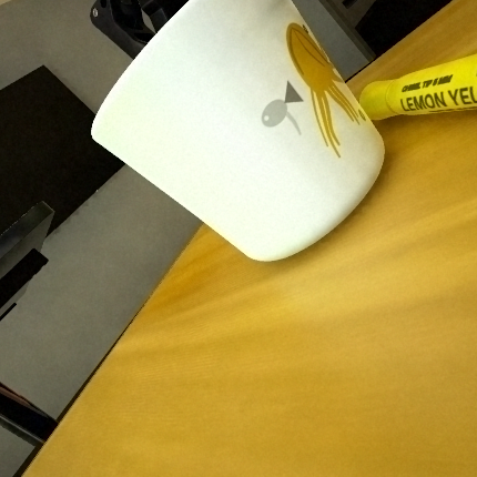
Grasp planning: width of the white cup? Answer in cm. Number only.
8.6
